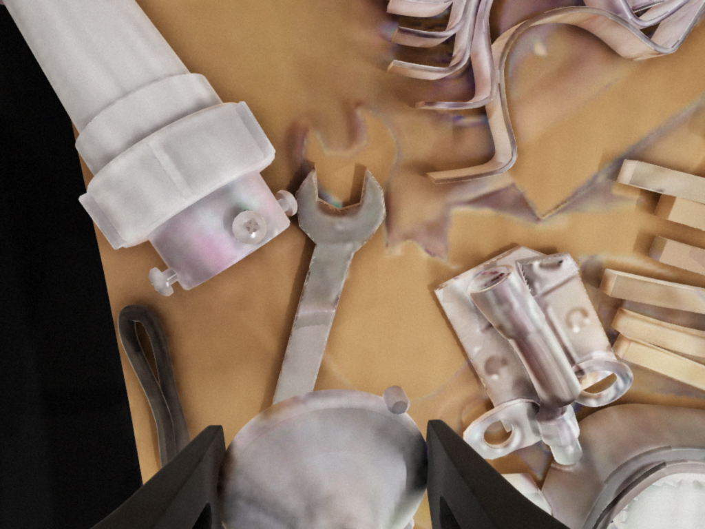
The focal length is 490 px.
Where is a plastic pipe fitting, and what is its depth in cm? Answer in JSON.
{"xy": [153, 125], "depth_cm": 9.4}
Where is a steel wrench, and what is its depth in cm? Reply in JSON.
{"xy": [334, 242], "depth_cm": 13.3}
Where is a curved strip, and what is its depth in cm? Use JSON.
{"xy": [625, 44], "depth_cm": 11.9}
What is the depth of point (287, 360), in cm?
14.2
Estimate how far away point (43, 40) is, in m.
0.09
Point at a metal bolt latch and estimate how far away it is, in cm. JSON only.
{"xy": [529, 336], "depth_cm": 13.1}
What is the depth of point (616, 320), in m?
0.14
